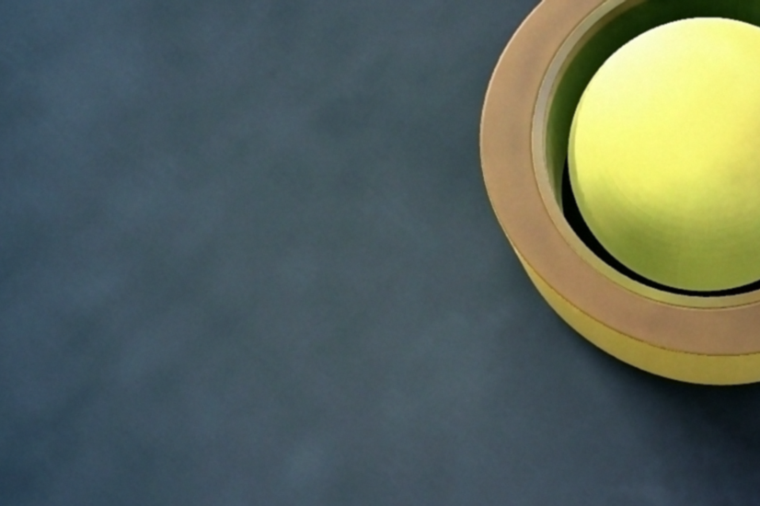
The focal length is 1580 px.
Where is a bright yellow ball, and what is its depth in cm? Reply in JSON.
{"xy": [709, 139], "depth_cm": 34.6}
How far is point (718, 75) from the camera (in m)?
0.350
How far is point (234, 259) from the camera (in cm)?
42.7
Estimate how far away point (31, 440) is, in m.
0.426
